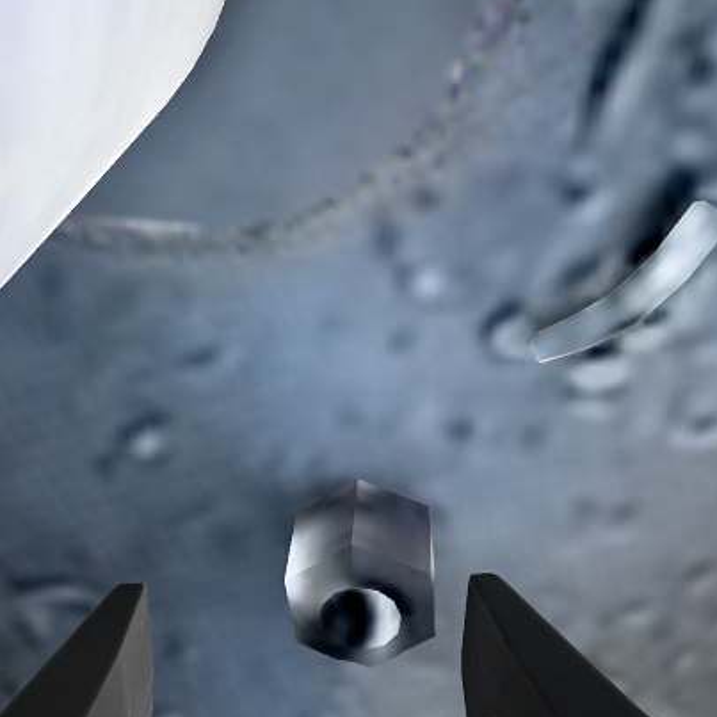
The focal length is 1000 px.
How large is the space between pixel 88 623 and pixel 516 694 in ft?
0.130

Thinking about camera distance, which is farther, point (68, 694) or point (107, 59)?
point (68, 694)

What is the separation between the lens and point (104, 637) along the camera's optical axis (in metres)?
0.091

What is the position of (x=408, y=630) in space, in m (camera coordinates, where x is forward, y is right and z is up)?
(0.103, 0.005, -0.028)

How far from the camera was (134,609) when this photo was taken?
9.8 cm

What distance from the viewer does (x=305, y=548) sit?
10.5 centimetres

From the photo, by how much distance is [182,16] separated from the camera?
0.067 m

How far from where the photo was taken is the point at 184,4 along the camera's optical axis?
0.067 meters

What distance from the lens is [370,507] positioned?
0.349 feet

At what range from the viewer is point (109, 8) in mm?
49

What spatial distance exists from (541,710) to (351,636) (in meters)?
0.031

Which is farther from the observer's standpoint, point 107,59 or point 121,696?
point 121,696

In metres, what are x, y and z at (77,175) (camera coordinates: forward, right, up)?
(0.056, -0.016, 0.010)

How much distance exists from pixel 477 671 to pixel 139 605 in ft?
0.115

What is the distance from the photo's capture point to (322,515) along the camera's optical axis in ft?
0.356

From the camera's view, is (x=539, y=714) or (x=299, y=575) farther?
(x=299, y=575)

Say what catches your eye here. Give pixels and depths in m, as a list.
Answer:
- nut (363,591): 0.113 m
- curved grey strip (689,232): 0.091 m

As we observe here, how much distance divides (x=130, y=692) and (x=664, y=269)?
64 millimetres
